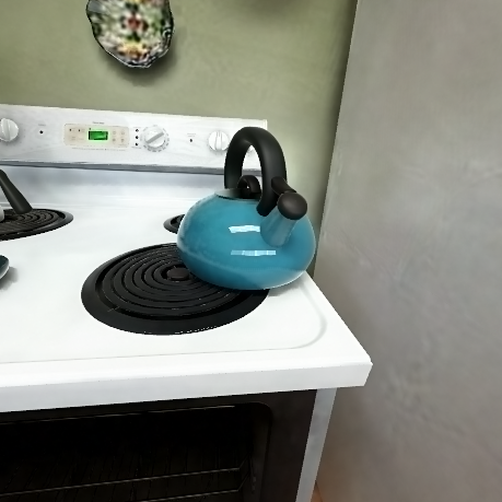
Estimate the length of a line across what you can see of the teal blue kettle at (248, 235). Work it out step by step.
Real size ~ 14.7 cm
Endpoints: (218, 285), (286, 175)
Size in pixels = sqrt((286 - 218)**2 + (285 - 175)**2) = 129 px
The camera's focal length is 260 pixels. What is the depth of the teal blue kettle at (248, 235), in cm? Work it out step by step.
Depth = focal length * real size / size in pixels = 260 * 14.7 / 129 = 29.6 cm
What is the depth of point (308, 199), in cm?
93.1
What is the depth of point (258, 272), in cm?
28.6
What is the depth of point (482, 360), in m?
0.343
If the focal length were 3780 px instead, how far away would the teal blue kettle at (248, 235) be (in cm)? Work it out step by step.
Depth = focal length * real size / size in pixels = 3780 * 14.7 / 129 = 430.7 cm
